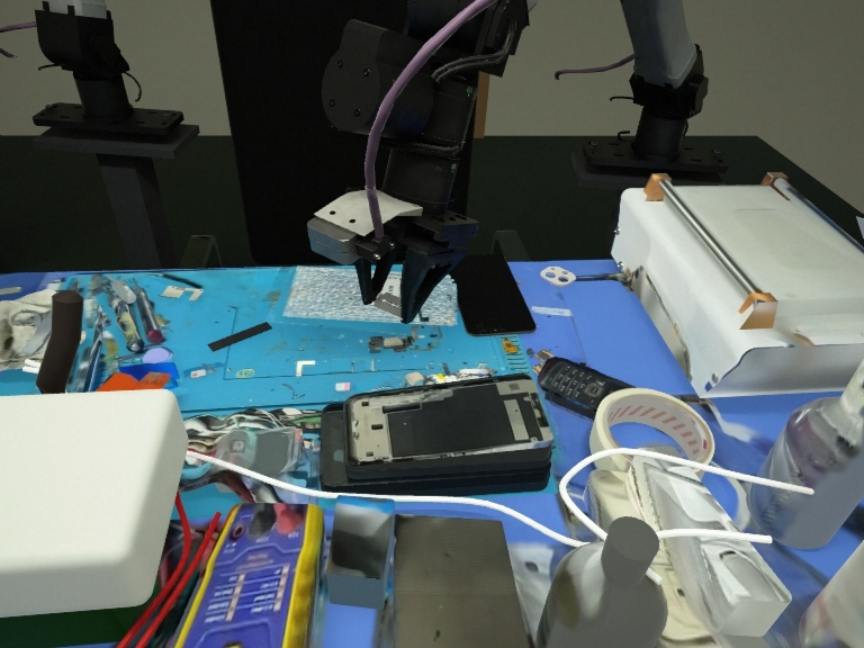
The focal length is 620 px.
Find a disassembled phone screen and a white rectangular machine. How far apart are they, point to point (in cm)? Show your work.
Disassembled phone screen: pixel (399, 435), depth ≈ 44.9 cm
White rectangular machine: pixel (772, 296), depth ≈ 47.6 cm
Gap across the image ≈ 30.1 cm
Depth gap = 47.6 − 44.9 = 2.7 cm
Straight-line distance = √(gap across the image² + depth gap²) = √(30.1² + 2.7²) = 30.2 cm
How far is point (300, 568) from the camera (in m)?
0.381
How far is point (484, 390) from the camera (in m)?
0.482
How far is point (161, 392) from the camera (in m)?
0.380
